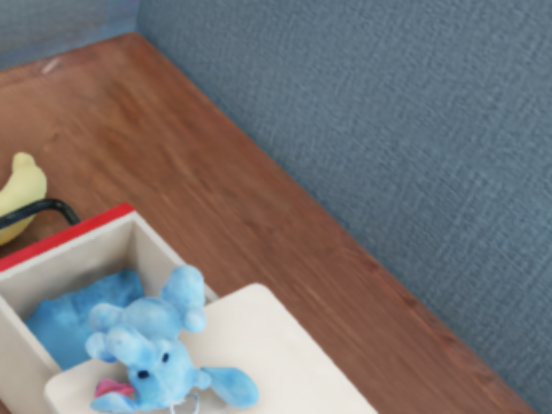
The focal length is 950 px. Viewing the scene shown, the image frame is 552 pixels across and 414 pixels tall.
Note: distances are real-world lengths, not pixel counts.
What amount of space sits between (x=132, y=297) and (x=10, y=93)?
26.0 cm

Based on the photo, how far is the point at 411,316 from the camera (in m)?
0.724

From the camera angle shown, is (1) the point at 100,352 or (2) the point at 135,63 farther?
(2) the point at 135,63

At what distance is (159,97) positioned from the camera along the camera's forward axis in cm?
83.0

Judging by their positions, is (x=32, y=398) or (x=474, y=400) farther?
(x=474, y=400)

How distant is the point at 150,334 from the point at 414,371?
260mm

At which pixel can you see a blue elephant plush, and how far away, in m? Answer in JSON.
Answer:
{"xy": [162, 382], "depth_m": 0.474}

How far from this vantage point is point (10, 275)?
0.553 metres

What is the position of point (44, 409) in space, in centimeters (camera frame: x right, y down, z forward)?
(-13.4, 11.7, 54.4)

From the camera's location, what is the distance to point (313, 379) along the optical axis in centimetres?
53.5

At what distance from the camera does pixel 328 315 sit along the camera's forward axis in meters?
0.705

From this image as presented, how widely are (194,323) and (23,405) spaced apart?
0.143 meters

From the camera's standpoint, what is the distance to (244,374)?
507mm

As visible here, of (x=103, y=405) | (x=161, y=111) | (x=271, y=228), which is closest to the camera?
(x=103, y=405)

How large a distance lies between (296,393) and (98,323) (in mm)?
115

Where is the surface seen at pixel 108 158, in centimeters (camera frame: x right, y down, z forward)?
(-13.5, -3.9, 76.3)

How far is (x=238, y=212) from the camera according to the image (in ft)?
2.480

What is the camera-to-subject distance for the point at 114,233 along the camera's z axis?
60.4cm
